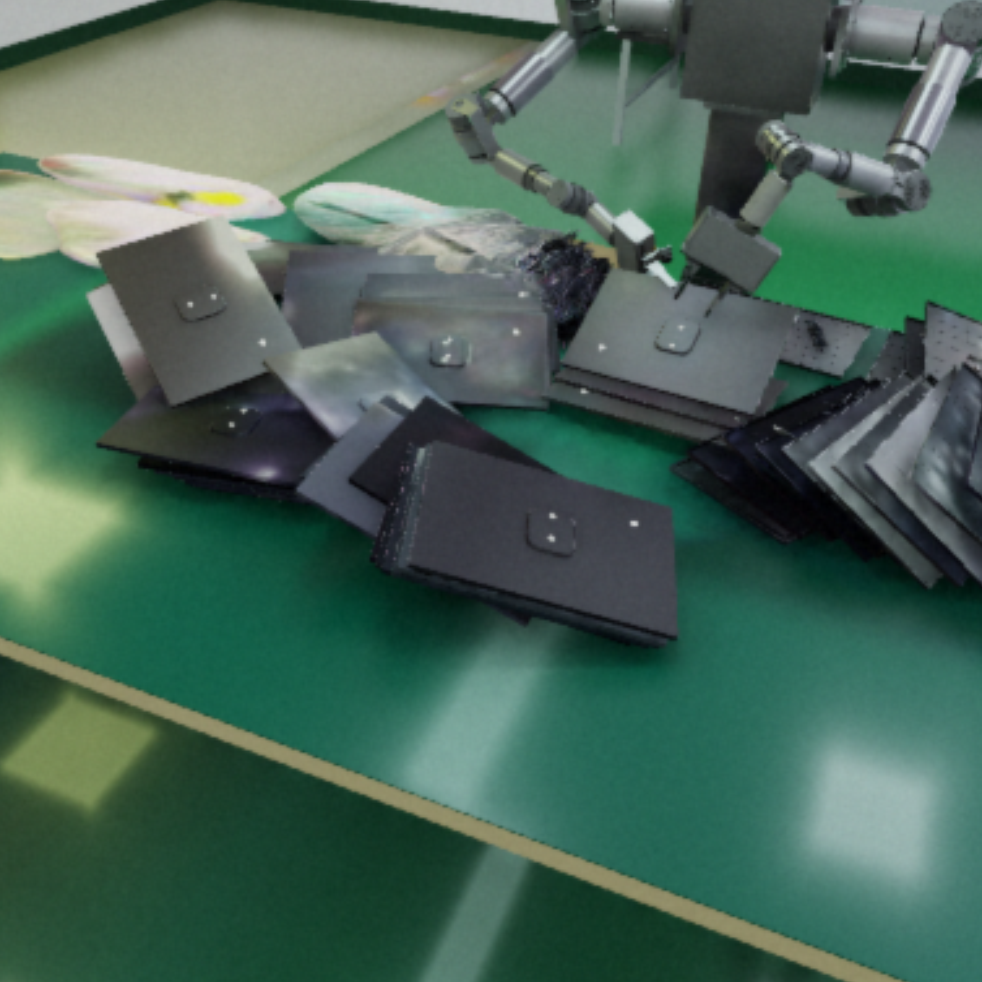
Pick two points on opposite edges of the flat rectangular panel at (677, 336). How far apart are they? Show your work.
True size ~ 37.1 cm
Opposite edges: (587, 312), (775, 362)
Size in pixels = sqrt((775 - 587)**2 + (362 - 312)**2) = 195 px
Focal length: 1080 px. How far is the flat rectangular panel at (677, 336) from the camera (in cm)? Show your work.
Distance from the camera = focal length * true size / size in pixels = 1080 * 37.1 / 195 = 205.5 cm
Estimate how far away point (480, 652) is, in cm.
145.4
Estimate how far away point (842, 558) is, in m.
1.64
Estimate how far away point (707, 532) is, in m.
1.68
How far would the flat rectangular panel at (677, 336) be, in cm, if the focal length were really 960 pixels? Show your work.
Distance from the camera = focal length * true size / size in pixels = 960 * 37.1 / 195 = 182.6 cm
